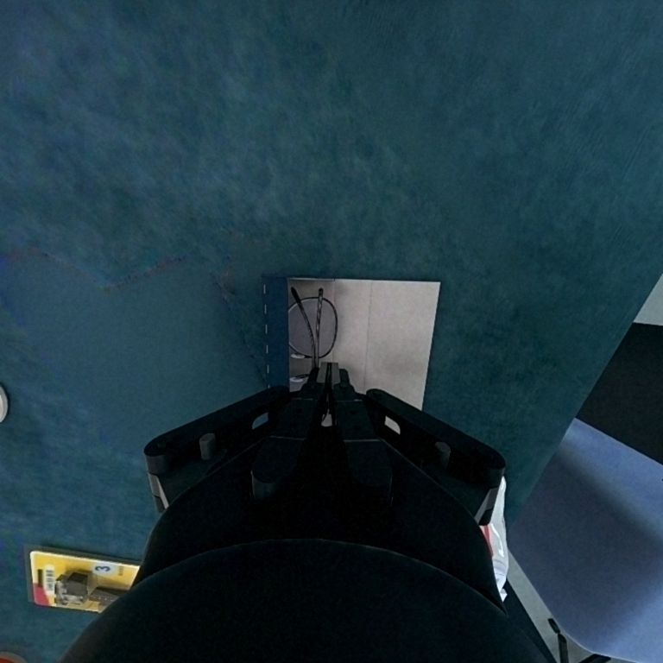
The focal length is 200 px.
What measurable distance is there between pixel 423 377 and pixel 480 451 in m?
0.109

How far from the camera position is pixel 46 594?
236mm

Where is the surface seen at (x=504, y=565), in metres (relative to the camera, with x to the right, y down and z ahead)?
(0.144, 0.194, 0.163)

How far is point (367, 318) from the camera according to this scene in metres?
0.164

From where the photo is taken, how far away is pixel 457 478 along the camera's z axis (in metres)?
0.067

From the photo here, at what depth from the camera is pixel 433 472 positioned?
0.069 m

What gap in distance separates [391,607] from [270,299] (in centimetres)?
13.4

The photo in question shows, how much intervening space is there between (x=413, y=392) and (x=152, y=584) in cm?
18.2

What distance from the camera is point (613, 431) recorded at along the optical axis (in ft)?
0.769

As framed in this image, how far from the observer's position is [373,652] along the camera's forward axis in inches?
0.66

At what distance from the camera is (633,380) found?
9.17 inches

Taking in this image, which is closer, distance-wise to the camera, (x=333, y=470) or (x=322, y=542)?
(x=322, y=542)

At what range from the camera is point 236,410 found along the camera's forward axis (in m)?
0.088

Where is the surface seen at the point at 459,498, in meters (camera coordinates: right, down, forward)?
(0.040, 0.052, 0.061)

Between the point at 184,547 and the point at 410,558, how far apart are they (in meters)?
0.049

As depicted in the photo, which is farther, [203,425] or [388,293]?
[388,293]

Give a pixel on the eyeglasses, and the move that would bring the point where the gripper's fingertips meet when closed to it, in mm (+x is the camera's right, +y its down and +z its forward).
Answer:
(312, 341), offset (-12, -28, -1)

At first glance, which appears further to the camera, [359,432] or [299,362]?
[299,362]
